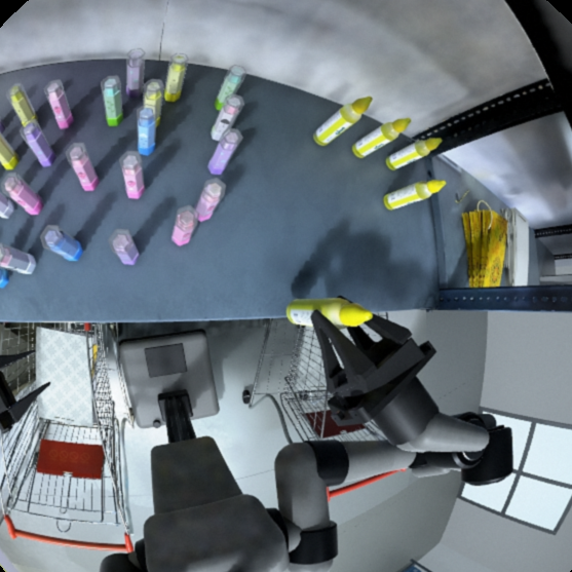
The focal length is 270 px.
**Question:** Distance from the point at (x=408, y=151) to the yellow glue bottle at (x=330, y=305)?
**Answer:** Approximately 13.9 inches.

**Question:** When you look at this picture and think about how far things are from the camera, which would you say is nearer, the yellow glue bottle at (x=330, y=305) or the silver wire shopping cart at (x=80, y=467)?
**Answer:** That's the yellow glue bottle.

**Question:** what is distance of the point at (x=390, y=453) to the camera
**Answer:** 16.0 inches, roughly.

